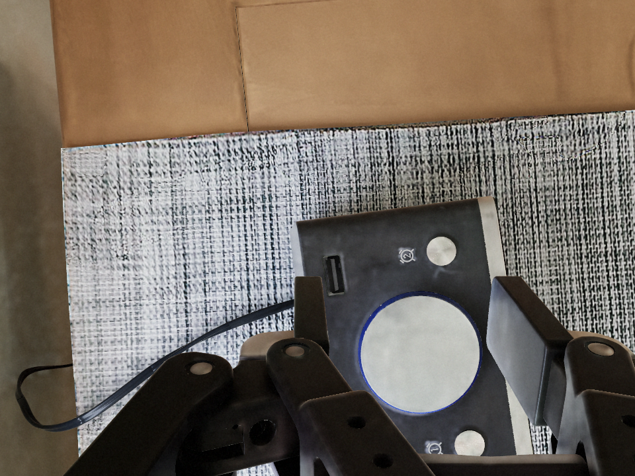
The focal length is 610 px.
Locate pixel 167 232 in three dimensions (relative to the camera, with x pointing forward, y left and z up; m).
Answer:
(0.266, 0.065, 0.002)

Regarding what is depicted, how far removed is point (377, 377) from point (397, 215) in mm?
54

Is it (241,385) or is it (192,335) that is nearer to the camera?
(241,385)

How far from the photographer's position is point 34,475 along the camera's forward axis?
1.270 ft

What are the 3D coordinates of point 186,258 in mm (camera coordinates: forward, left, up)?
(266, 57, -9)

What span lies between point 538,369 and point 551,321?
12mm

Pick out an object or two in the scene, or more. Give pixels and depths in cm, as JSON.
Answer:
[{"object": "clock power cable", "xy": [261, 312], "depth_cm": 26.3}]

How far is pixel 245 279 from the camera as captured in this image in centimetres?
26.7

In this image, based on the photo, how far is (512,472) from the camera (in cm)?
9.3

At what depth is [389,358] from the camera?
20.1 cm

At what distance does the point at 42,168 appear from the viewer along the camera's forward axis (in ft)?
1.481

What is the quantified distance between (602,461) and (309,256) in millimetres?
128

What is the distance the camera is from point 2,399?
1.158ft

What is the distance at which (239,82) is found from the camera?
27.3 centimetres

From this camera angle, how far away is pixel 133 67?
270 mm

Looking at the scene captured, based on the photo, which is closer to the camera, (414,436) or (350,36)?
(414,436)

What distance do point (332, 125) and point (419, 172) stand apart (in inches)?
1.74

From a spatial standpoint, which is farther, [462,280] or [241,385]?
[462,280]
